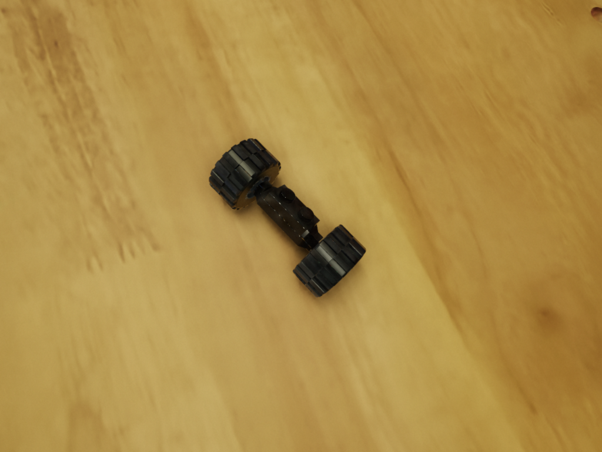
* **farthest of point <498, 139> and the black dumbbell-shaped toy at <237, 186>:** point <498, 139>
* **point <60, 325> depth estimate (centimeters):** 9
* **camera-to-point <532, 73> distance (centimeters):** 14
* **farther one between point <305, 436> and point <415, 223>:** point <415, 223>
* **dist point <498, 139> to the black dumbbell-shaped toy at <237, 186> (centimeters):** 11
